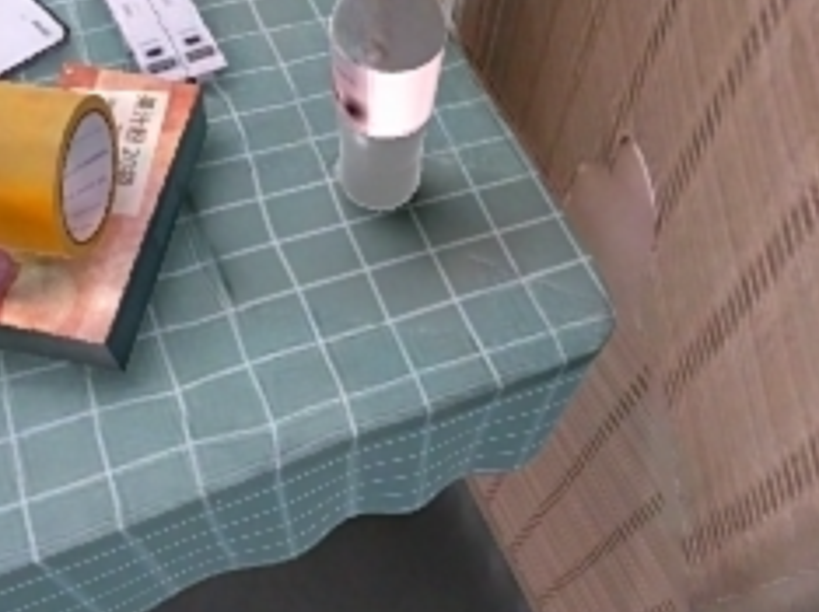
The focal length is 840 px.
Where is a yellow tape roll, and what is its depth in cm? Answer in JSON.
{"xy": [15, 162], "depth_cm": 43.3}
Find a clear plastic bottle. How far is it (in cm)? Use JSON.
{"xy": [383, 8], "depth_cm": 44.4}
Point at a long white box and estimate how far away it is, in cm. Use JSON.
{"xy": [159, 22], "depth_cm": 64.9}
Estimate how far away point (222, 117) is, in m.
0.628
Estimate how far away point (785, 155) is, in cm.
40.0
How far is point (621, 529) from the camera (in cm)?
74.5
